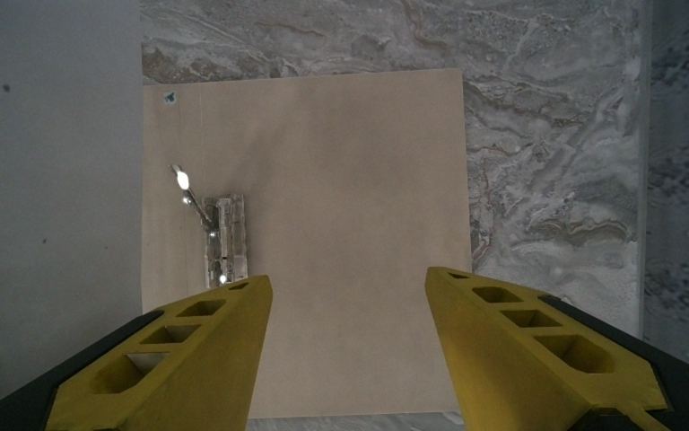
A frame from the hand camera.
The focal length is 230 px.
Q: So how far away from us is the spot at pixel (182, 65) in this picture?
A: 0.210 m.
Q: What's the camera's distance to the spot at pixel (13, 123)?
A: 0.061 m.
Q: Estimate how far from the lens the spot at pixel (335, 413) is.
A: 0.205 m.
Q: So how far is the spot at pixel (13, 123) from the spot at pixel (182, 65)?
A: 0.197 m.
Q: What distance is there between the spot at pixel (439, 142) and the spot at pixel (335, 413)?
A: 0.262 m.
